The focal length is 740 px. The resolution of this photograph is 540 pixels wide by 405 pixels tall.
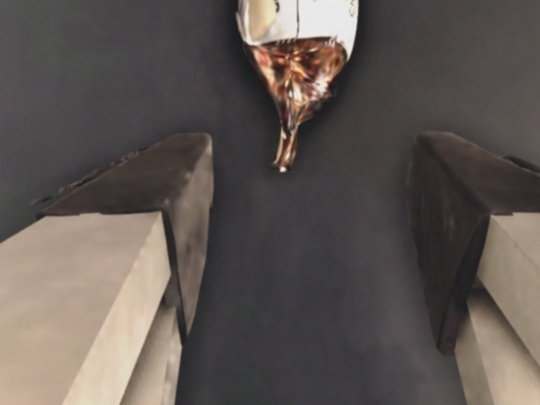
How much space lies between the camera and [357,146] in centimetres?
13.6

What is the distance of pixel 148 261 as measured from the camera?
69 millimetres

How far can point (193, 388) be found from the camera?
0.127 meters

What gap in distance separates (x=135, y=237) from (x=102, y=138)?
73mm

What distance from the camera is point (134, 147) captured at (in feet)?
0.447

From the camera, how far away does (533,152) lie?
135 millimetres

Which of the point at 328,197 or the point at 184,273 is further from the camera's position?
the point at 328,197

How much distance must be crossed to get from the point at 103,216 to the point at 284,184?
0.214 feet

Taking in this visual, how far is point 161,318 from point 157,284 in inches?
0.43

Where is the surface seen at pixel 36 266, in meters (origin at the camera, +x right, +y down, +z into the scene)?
(-0.019, 0.005, 0.062)

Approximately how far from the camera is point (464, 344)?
0.278 feet

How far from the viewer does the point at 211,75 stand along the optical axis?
5.47 inches

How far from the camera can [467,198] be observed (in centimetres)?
7.7

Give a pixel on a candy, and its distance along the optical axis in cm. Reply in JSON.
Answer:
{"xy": [294, 79], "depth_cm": 13.0}

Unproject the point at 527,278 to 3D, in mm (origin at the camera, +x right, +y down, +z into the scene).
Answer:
(22, 7, 64)

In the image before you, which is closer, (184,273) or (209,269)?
(184,273)

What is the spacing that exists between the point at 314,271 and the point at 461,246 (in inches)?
2.15
